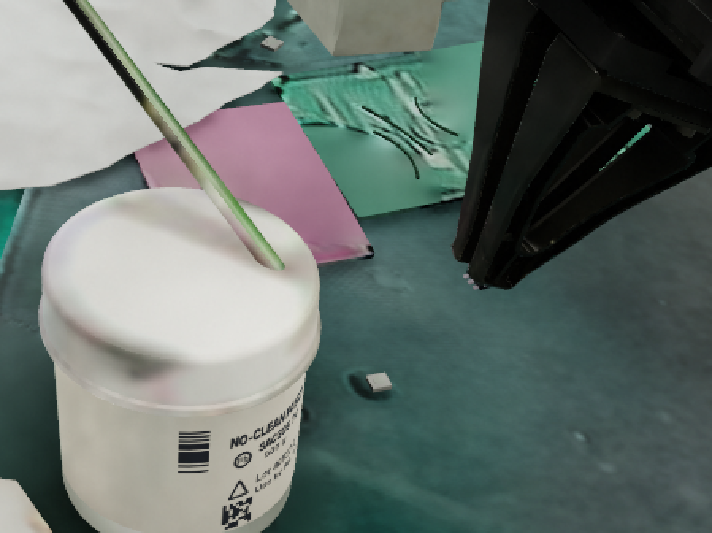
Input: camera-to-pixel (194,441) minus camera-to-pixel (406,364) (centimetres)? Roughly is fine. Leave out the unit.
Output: -9
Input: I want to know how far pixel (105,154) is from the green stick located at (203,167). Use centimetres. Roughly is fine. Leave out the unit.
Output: 14
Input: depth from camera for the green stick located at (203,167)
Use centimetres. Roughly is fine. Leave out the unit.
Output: 50
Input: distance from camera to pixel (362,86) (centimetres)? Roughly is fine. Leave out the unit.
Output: 68
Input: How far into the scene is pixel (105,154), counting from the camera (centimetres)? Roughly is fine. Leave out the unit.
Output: 64
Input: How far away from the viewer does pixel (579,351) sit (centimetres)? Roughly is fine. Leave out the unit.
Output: 59
